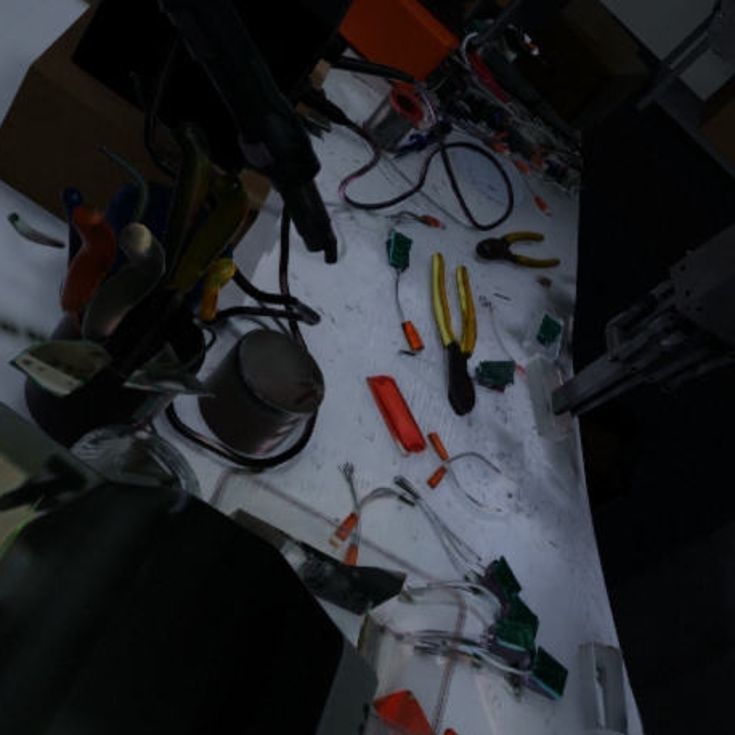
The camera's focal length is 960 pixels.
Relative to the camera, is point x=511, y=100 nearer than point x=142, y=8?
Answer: No.
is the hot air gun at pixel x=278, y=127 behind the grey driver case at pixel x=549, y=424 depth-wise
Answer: No.
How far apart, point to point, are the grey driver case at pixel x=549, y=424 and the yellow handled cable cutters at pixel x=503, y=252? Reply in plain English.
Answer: Straight-line distance, the grey driver case at pixel x=549, y=424 to the yellow handled cable cutters at pixel x=503, y=252: 31.5 cm.
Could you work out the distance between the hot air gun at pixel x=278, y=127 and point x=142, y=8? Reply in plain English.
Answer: Straight-line distance, the hot air gun at pixel x=278, y=127 to point x=142, y=8: 11.4 cm.
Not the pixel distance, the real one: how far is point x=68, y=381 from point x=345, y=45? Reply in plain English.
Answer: Going straight from point x=68, y=381 to point x=345, y=45 covers 38.1 cm.
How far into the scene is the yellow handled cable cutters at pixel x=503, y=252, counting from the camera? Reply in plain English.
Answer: By my estimate, the yellow handled cable cutters at pixel x=503, y=252 are 100.1 cm from the camera.
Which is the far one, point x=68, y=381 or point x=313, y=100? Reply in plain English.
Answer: Comparing point x=68, y=381 with point x=313, y=100, the object at greater depth is point x=313, y=100.
